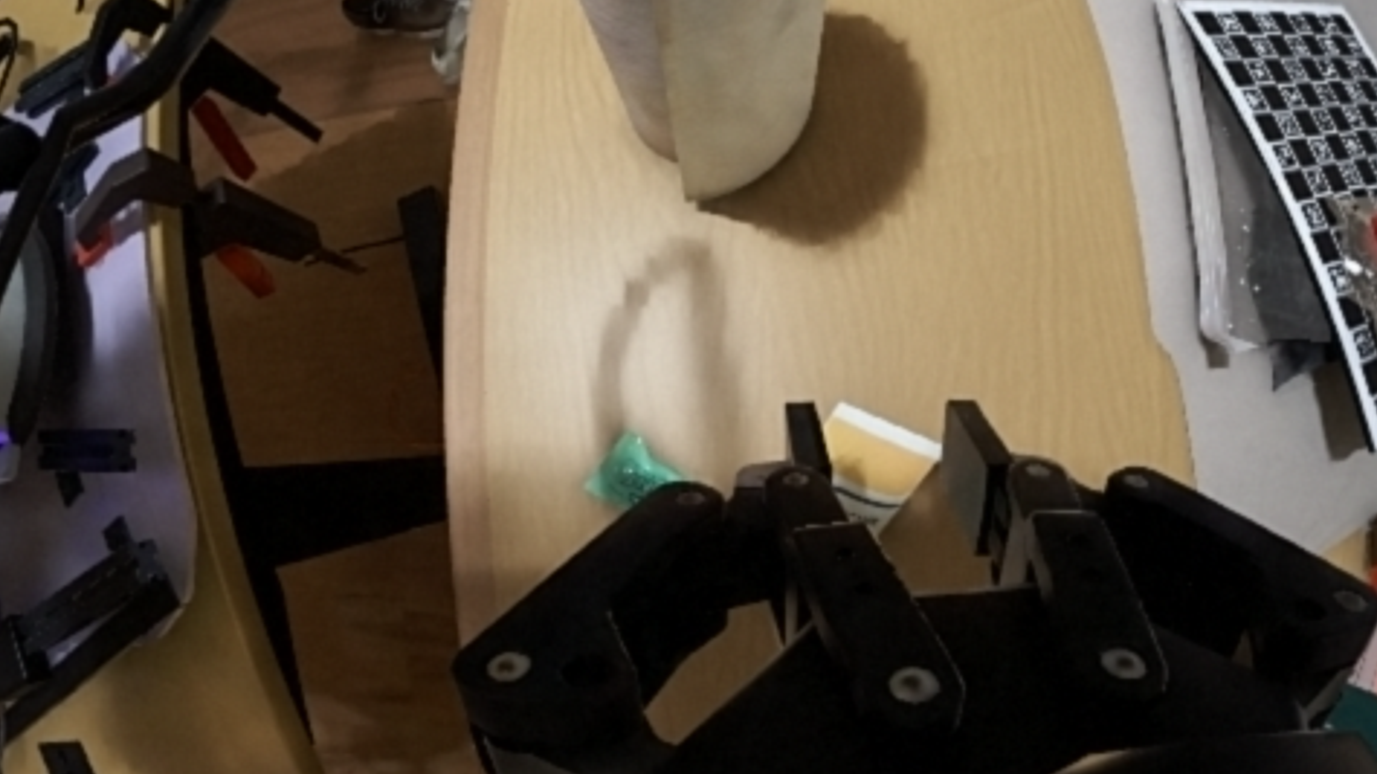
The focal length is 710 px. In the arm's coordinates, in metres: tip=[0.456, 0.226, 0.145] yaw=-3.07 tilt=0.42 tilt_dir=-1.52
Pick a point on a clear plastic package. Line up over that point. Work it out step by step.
Clear plastic package: pixel (1271, 282)
Where the gripper would land: (827, 434)
Gap right in the image ≈ 0.255 m
Gap up in the image ≈ 0.075 m
Image right, in the arm's axes = (cos(yaw), sin(yaw)) = (cos(-3.07), sin(-3.07)) = (-0.997, -0.072)
Image up, in the arm's axes = (-sin(yaw), cos(yaw)) = (0.072, -0.997)
Move = gap right × image right + gap up × image up = 0.255 × (-0.997, -0.072) + 0.075 × (0.072, -0.997) = (-0.249, -0.093) m
Goal = tip + move = (0.456, 0.226) + (-0.249, -0.093) = (0.207, 0.133) m
Length of the move = √((-0.249)² + (-0.093)²) = 0.266 m
Lined up before the move (within 0.02 m)? 0.266 ≥ 0.02, so no
